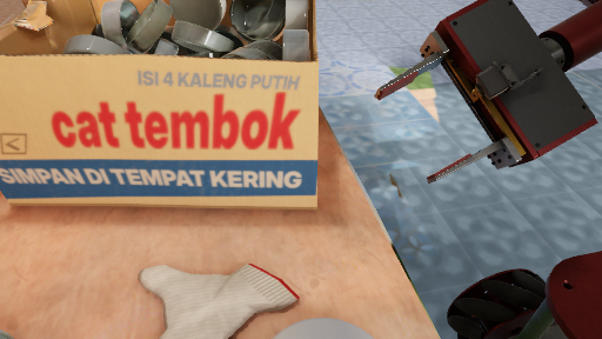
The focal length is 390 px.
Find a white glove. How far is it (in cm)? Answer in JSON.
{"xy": [222, 301], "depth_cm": 37.1}
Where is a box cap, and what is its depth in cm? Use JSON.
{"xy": [140, 38], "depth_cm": 63.4}
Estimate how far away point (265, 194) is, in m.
0.47
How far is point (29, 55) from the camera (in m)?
0.36
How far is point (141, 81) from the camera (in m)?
0.38
